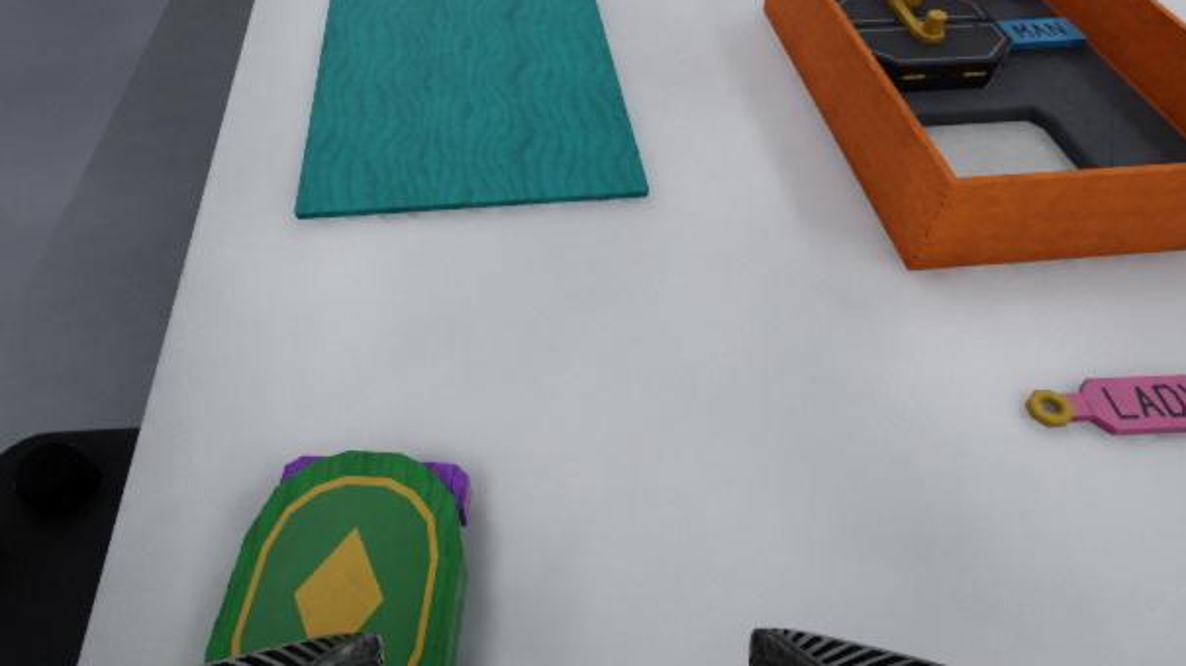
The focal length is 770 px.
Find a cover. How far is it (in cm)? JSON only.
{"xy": [555, 116], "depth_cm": 37.4}
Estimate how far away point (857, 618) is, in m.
0.224
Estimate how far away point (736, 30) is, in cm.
43.6
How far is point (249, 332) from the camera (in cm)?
29.0
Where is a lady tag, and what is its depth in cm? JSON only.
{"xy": [1132, 406], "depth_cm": 26.7}
